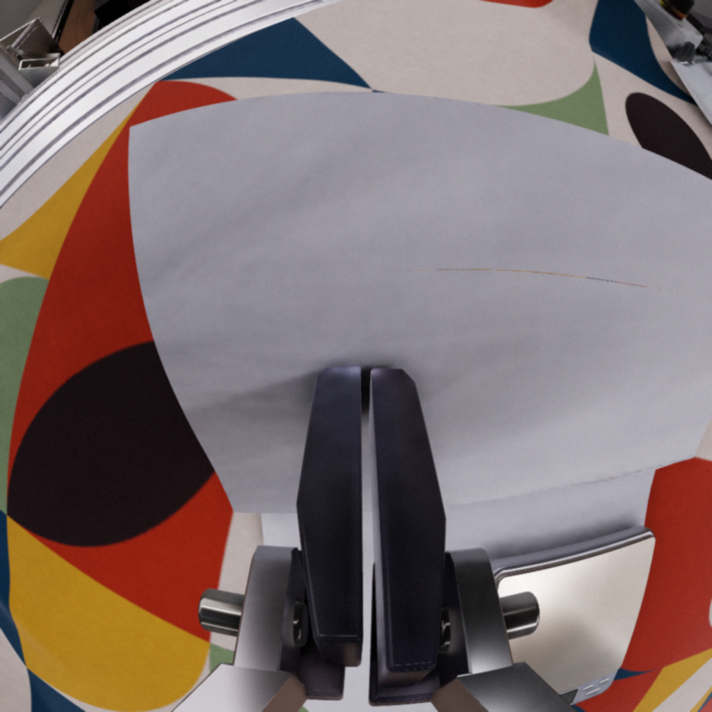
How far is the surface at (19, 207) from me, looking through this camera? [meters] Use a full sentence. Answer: In camera coordinates, the surface at (19, 207) has a depth of 0.175m.
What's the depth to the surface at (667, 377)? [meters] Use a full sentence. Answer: The surface at (667, 377) is at a depth of 0.091m.
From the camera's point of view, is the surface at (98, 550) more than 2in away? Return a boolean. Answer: true
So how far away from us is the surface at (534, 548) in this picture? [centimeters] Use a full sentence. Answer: The estimated depth of the surface at (534, 548) from the camera is 14.7cm.
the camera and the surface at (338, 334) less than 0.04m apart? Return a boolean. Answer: false
